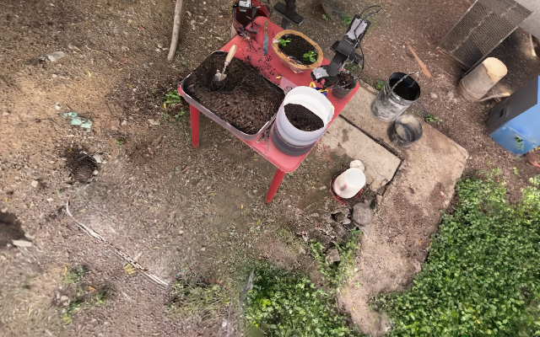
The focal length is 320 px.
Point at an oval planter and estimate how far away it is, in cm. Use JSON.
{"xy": [294, 54], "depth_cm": 181.3}
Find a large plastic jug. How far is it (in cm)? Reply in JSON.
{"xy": [311, 114], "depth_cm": 162.1}
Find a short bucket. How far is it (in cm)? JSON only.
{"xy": [401, 131], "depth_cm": 272.9}
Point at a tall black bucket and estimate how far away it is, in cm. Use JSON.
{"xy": [397, 86], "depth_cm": 256.3}
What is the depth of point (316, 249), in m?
2.186
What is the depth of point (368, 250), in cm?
227.6
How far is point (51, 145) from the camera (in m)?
2.197
